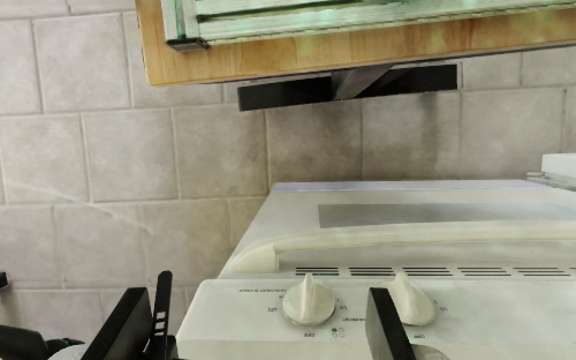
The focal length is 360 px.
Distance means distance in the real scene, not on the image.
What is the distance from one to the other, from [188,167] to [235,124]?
216 mm

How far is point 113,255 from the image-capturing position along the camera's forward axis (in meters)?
1.25

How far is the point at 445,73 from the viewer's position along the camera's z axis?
98.3 centimetres

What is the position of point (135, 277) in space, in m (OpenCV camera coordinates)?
(-0.534, 0.341, 1.255)

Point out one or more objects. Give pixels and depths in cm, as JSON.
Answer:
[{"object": "oven door", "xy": [449, 231], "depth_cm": 38.8}, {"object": "burner knob", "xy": [301, 305], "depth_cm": 32.6}]

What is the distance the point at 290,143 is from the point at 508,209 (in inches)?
25.72

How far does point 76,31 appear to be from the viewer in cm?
115.2

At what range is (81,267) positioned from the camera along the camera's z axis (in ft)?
4.14

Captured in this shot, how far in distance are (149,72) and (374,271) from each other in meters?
0.35

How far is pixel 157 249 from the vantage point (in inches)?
48.69

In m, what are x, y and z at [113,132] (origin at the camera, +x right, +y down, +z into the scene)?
(-0.579, -0.159, 1.190)

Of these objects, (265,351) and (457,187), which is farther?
(457,187)

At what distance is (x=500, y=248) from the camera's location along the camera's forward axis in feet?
1.53

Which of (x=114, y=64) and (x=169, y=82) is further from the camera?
(x=114, y=64)

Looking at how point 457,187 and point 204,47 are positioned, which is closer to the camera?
point 204,47

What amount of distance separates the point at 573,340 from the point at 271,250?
278mm

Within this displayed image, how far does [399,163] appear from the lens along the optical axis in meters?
1.15

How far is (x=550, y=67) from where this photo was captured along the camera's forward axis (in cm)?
108.3
